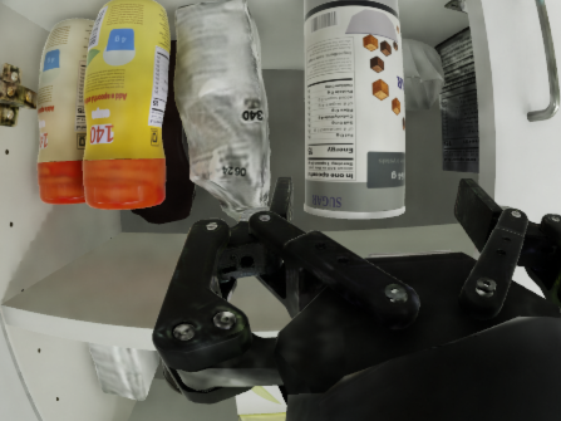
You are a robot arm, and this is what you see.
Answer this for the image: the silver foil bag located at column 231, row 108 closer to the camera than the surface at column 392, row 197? No.
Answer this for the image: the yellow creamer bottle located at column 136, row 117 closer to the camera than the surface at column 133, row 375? Yes.
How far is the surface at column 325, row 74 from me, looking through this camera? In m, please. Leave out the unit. 0.20
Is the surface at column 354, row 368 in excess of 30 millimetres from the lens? Yes.
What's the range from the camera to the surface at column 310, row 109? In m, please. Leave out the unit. 0.22
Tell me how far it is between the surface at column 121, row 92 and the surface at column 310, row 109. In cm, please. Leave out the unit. 14
